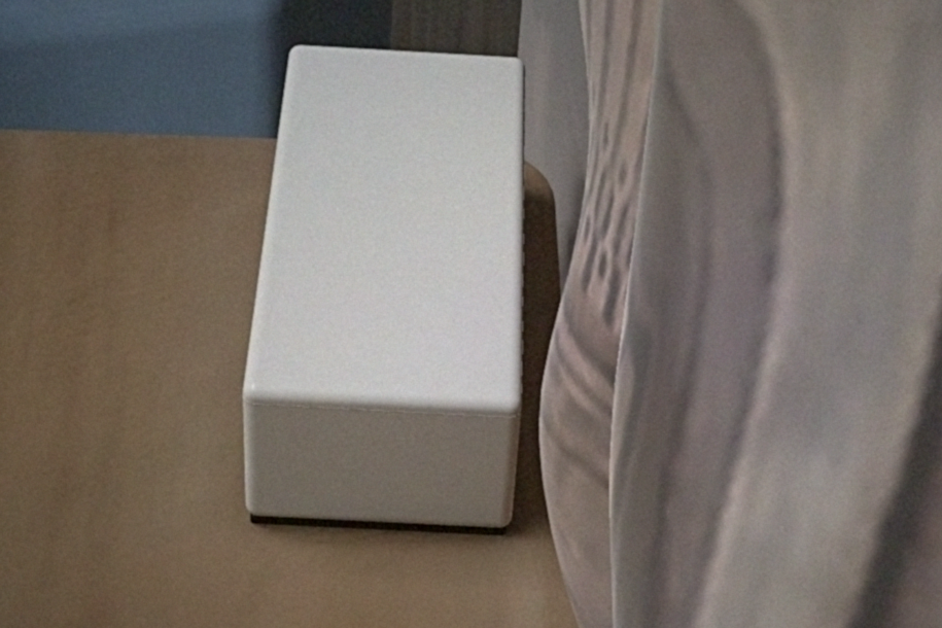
How about the white box, does it exceed 0.03 meters across? Reply YES or NO.
Answer:
YES.
Need depth of the white box from the camera. In m, please. Reply in plain English.
Answer:
0.544 meters or so.
